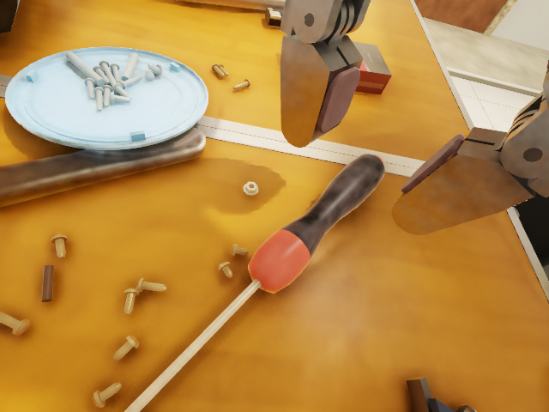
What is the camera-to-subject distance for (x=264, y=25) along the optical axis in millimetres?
327

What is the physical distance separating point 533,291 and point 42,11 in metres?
0.451

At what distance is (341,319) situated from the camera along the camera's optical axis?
0.162 m

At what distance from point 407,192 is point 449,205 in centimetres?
1.8

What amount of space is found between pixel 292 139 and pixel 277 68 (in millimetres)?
157

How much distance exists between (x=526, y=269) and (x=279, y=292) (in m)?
0.182

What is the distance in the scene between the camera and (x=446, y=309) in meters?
0.178

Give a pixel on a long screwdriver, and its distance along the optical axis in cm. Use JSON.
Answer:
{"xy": [273, 269], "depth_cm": 14.2}

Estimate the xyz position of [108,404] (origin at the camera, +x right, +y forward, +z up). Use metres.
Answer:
(-0.069, 0.122, -0.083)

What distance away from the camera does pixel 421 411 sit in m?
0.138

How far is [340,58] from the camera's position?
138 mm

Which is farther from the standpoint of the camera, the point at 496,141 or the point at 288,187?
the point at 288,187

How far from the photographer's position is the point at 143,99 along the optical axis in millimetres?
216

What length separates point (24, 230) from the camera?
6.05 inches

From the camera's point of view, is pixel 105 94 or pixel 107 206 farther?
pixel 105 94

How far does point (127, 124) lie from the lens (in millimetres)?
195

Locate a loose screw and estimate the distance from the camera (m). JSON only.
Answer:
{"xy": [141, 284], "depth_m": 0.145}

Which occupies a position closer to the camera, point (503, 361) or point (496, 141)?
point (496, 141)

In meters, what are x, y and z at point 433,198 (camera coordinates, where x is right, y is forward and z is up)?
(0.070, 0.128, 0.003)
